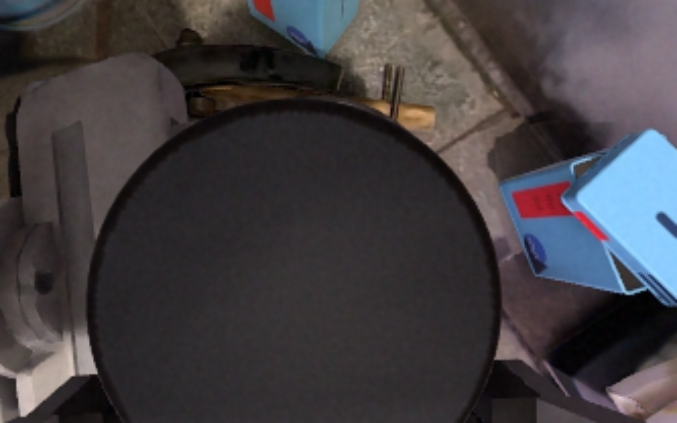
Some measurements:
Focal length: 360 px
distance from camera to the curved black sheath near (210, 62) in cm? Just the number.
39.0
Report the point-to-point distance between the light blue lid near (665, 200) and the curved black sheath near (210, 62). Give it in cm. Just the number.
43.2
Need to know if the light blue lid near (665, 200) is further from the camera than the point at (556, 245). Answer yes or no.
no
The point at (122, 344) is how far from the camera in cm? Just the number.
6.5
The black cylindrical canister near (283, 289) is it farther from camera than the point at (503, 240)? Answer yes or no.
no
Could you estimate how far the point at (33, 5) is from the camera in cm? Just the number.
39.2
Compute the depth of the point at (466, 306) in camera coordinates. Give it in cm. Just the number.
7.3
